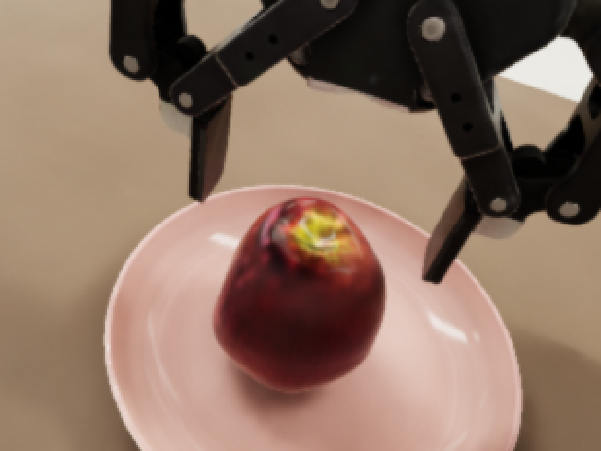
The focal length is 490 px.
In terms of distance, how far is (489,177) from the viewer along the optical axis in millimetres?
141

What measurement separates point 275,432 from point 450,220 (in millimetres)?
122

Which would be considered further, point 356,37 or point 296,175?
point 296,175

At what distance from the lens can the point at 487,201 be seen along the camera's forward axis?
14.6cm

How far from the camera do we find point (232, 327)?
0.644 ft

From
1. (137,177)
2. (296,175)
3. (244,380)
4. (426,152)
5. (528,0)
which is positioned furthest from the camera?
(426,152)

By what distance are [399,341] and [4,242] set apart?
0.223 m

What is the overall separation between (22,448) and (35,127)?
227mm

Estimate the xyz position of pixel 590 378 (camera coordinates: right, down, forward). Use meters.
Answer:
(0.166, 0.088, 0.283)

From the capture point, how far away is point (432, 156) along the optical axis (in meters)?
0.421

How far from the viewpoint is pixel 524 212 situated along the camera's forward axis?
15.2 centimetres

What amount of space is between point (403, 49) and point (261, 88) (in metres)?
0.333

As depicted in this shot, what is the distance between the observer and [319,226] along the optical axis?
0.199 metres

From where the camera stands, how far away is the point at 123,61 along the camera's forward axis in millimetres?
149

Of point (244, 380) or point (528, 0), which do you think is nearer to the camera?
point (528, 0)

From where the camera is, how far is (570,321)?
313 millimetres

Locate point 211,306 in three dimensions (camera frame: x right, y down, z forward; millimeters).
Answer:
(-47, 43, 257)

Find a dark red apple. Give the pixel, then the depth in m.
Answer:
(308,277), 0.182 m
